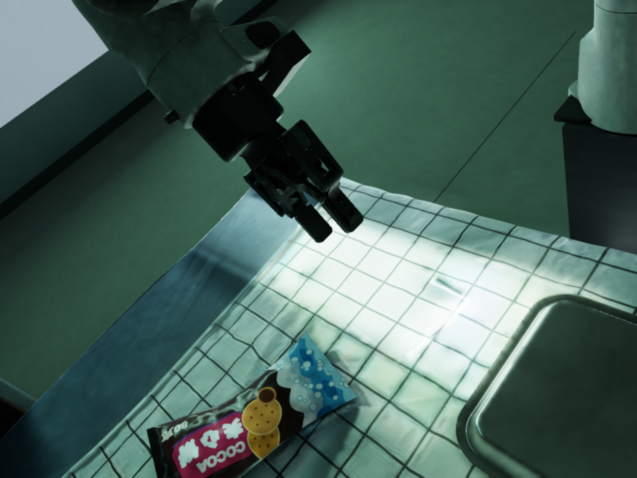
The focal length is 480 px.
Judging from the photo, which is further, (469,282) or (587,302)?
(469,282)

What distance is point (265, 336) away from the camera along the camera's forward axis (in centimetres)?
58.3

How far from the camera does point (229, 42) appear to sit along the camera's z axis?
0.414m

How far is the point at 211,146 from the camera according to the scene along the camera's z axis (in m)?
0.442

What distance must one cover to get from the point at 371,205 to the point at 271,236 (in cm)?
15.6

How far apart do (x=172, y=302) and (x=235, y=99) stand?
1.258ft

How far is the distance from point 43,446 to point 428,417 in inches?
19.11

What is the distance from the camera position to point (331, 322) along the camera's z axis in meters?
0.557

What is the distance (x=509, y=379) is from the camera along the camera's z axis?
415mm

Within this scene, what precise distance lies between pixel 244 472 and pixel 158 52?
0.382m

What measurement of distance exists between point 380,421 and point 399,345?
8.2 cm

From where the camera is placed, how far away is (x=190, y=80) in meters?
0.402

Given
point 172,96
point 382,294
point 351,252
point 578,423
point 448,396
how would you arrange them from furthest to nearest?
point 351,252 > point 382,294 > point 448,396 > point 172,96 > point 578,423

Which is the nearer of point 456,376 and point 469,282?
point 456,376

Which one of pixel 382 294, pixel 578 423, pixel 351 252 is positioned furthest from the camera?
pixel 351 252

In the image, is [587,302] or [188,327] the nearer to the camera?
[587,302]

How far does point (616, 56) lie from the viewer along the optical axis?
0.534 meters

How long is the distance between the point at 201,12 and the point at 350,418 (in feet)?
1.284

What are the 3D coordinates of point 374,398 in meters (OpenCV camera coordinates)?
(0.054, 0.156, 0.473)

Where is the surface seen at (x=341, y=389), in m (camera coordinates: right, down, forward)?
(0.023, 0.151, 0.486)

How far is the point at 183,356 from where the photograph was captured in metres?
0.619

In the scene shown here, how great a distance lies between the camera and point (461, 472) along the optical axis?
0.399m

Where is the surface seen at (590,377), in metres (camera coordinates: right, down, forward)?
(0.219, 0.112, 0.390)
